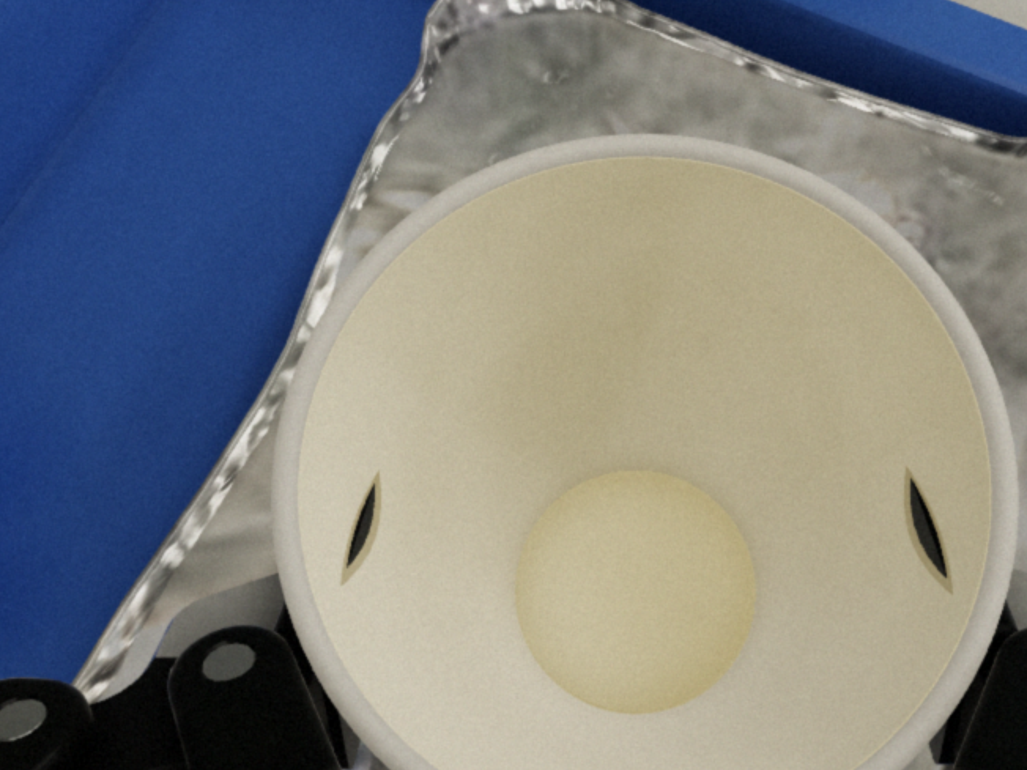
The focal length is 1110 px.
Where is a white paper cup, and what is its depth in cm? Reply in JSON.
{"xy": [662, 470], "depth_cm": 22.2}
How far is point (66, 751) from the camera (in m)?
0.103
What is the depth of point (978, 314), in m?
0.241
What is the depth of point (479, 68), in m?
0.233
